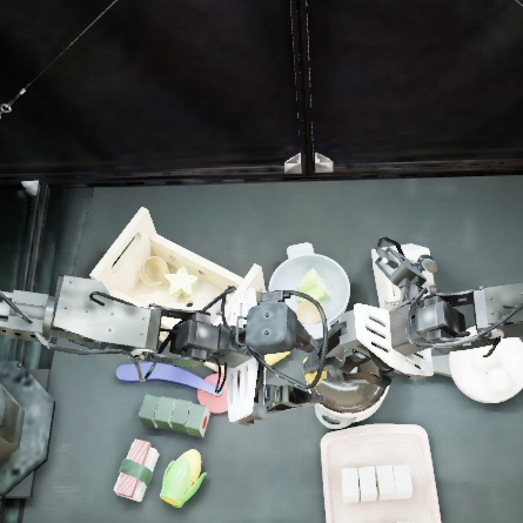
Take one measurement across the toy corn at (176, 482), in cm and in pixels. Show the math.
Physical span ≈ 5.7 cm
Opposite edges: (171, 499), (185, 457)
Span in pixels = √((185 - 171)² + (499 - 457)²) = 44 px
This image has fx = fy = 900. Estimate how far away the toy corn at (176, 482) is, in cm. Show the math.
Distance from the camera = focal length × physical span / span in pixels = 900 × 5.7 / 44 = 116.6 cm
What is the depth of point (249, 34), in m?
1.20
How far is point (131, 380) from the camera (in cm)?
130.1
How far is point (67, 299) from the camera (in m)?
0.92
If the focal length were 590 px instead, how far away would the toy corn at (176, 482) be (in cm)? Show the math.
Distance from the camera = focal length × physical span / span in pixels = 590 × 5.7 / 44 = 76.4 cm
